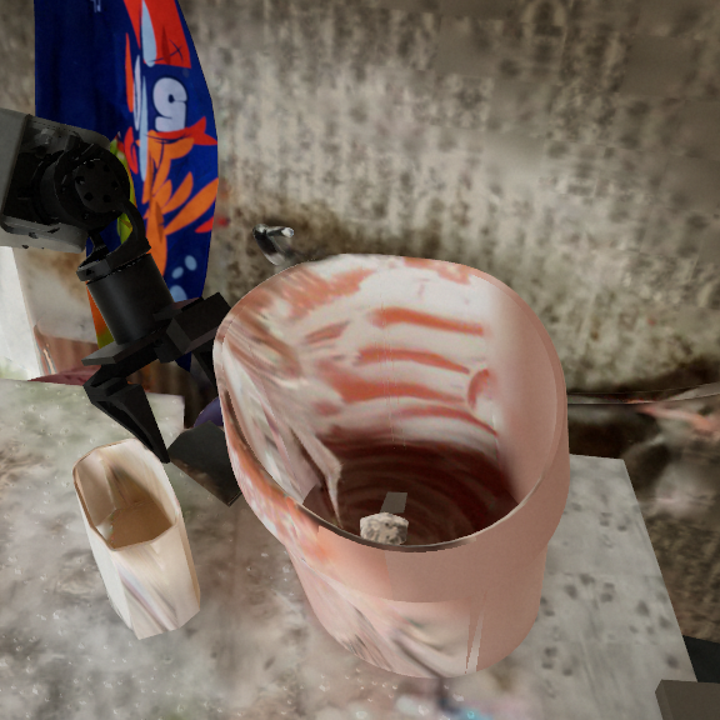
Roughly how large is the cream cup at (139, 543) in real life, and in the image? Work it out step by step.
Physical size ≈ 13.8 cm
Endpoints: (112, 442), (164, 632)
Size in pixels = sqrt((164 - 112)^2 + (632 - 442)^2) = 197 px
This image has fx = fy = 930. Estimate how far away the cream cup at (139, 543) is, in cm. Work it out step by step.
Depth = focal length * physical size / size in pixels = 930 * 13.8 / 197 = 65.1 cm
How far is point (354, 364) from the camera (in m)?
0.697
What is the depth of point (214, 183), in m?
1.178
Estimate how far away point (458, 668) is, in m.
0.613
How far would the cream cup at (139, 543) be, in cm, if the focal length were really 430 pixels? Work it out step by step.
Depth = focal length * physical size / size in pixels = 430 * 13.8 / 197 = 30.1 cm
